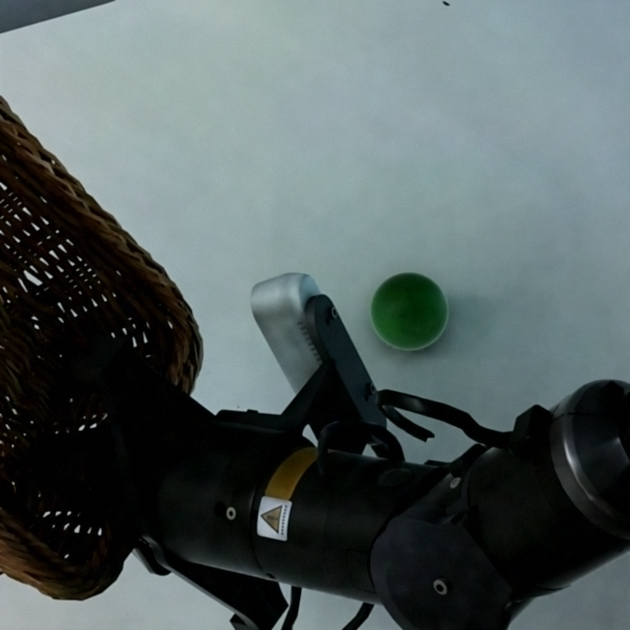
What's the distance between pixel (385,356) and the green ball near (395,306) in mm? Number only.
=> 40
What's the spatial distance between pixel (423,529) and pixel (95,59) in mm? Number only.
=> 591
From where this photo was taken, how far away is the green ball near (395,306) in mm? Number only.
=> 1024
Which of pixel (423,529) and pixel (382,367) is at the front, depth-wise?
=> pixel (423,529)
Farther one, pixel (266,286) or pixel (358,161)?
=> pixel (358,161)
